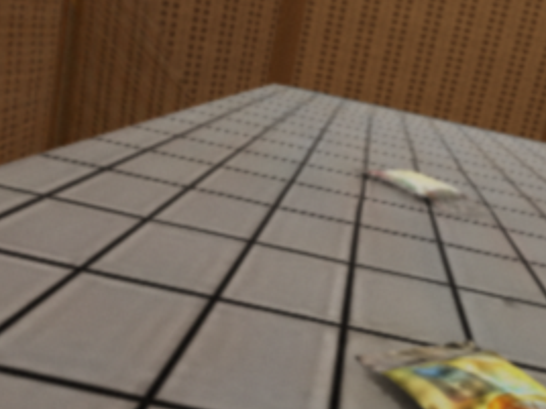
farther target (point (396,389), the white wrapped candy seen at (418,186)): The white wrapped candy seen at (418,186).
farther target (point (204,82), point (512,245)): Point (204,82).
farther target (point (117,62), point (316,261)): Point (117,62).
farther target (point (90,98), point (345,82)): Point (345,82).
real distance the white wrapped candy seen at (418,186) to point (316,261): 134 millimeters.
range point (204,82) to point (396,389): 1058 millimeters.
